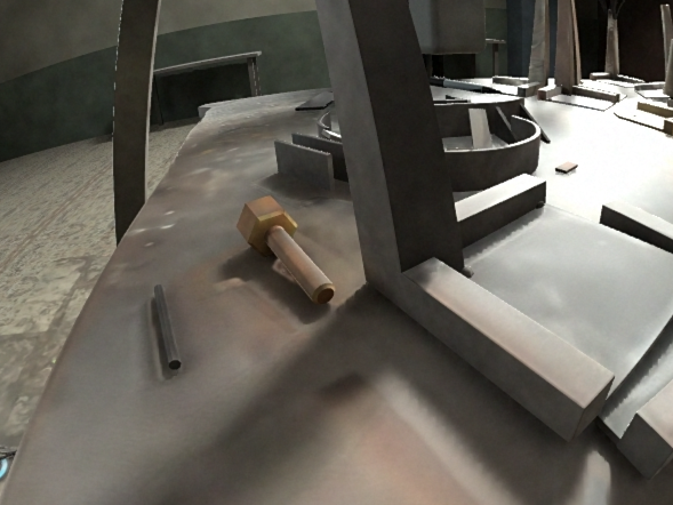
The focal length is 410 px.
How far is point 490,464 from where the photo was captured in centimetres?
9.9

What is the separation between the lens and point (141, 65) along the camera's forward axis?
248 millimetres

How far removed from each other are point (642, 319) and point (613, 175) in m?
0.210

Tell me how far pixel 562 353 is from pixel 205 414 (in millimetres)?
111

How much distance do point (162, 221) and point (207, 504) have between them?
0.207 metres

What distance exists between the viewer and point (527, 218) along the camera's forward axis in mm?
194

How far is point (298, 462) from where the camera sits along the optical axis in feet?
0.348

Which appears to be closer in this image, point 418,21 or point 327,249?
point 327,249

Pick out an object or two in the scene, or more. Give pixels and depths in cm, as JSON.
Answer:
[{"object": "bolt", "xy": [275, 226], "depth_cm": 19.8}, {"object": "metal bracket", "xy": [541, 14], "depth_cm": 55.5}]

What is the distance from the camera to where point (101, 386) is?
13.2 cm

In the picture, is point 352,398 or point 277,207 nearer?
point 352,398

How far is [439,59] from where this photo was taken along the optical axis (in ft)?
2.916

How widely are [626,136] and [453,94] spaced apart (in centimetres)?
30.8

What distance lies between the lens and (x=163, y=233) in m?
0.243

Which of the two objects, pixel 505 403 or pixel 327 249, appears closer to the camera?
pixel 505 403

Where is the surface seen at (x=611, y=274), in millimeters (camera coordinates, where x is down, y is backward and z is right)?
(10, -142, 114)

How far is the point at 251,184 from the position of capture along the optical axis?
305 millimetres

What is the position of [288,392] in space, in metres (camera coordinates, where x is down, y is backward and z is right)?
(0.047, -0.130, -0.016)
